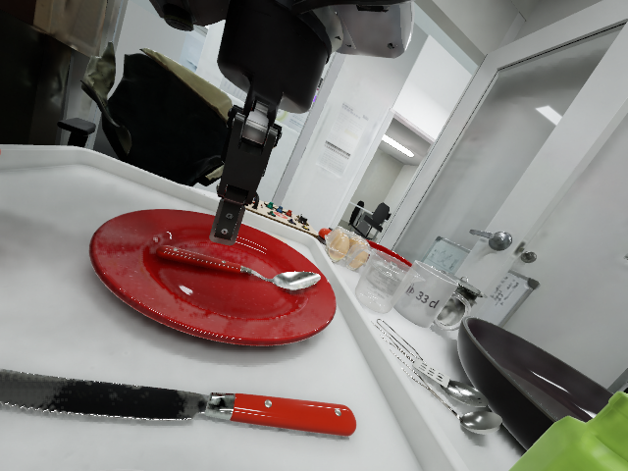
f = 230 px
| camera range to the slotted turner at pixel <444, 382> (cm) | 26.0 |
| camera range to the small steel ladle at pixel <484, 423> (cm) | 22.3 |
| camera range to the clear measuring cup at pixel <389, 282> (cm) | 34.5 |
| camera range to the spoon at pixel <288, 282> (cm) | 30.8 |
| camera range to the spot at <503, 344> (cm) | 41.4 |
| camera range to the knife at pixel <78, 394> (cm) | 10.9 |
| the spot at <246, 293> distance from viewpoint (cm) | 24.6 |
| foreground pick, the spot at <605, 353> vs the spot at <350, 443> | spot at <350, 443> |
